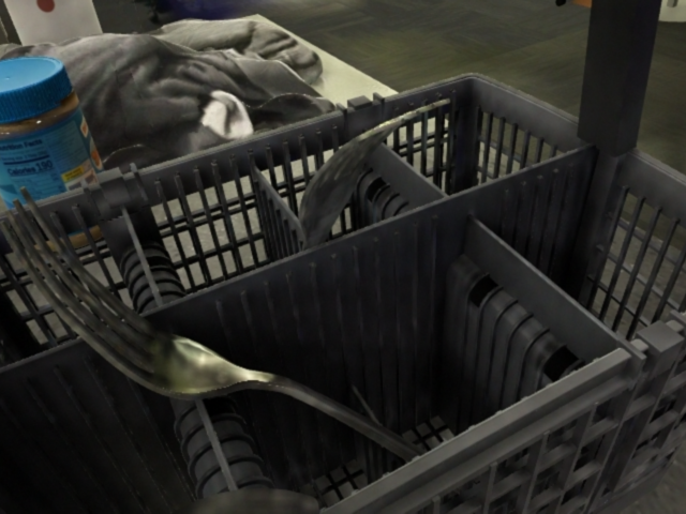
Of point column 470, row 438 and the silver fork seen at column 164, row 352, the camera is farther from the silver fork seen at column 164, row 352.
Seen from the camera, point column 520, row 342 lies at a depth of 18 cm.
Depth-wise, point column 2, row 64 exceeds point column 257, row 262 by 17 cm.
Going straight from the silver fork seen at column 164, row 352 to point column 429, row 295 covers 10 cm.
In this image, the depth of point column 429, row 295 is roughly 21 cm.
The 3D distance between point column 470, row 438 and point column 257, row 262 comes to 15 cm.
